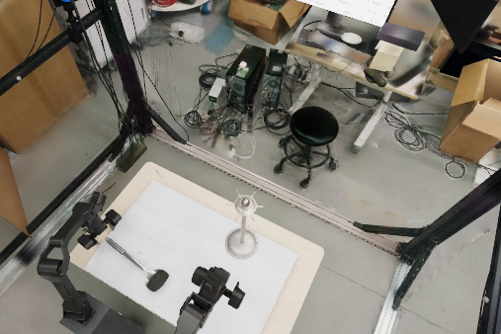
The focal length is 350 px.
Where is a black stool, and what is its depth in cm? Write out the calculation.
Pixel: (320, 121)
Opposite edges: (304, 189), (311, 105)
Size in pixels = sqrt((311 - 304)^2 + (189 - 105)^2) = 84 px
Real size ≈ 58.0 cm
Distance = focal length * real size / size in pixels = 350 * 58.0 / 84 = 241.7 cm
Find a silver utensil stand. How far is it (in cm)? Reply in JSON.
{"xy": [236, 243], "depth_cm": 155.5}
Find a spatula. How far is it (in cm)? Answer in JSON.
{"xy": [152, 280], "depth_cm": 147.1}
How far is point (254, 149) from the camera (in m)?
2.641
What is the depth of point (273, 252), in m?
1.559
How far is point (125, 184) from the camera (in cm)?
245.9
